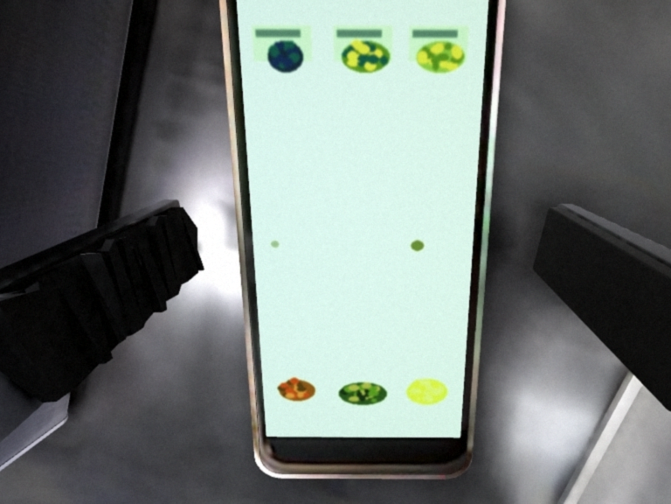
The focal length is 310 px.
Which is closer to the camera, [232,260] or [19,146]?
[19,146]

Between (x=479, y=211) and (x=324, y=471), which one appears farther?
(x=324, y=471)

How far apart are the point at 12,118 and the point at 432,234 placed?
10.3 cm

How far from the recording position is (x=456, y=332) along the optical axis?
94 millimetres

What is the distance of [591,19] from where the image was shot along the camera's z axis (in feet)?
0.271

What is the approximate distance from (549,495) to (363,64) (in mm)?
168

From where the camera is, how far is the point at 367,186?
0.295 feet

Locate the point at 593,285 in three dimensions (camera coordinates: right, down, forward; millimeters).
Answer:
(55, 7, 59)

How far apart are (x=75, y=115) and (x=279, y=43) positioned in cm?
5.7

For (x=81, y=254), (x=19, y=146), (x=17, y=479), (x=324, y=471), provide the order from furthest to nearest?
(x=17, y=479) → (x=324, y=471) → (x=19, y=146) → (x=81, y=254)

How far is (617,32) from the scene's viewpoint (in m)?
0.082

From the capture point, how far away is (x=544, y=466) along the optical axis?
0.111 meters

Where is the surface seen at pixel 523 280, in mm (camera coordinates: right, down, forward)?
(65, 10, 99)

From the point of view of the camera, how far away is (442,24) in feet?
0.261

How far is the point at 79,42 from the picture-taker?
0.086 meters

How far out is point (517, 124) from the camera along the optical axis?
90 mm

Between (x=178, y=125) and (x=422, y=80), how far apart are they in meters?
0.076

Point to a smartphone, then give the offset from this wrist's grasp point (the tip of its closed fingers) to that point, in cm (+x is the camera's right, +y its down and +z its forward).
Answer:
[390,260], offset (0.8, 0.7, 0.6)
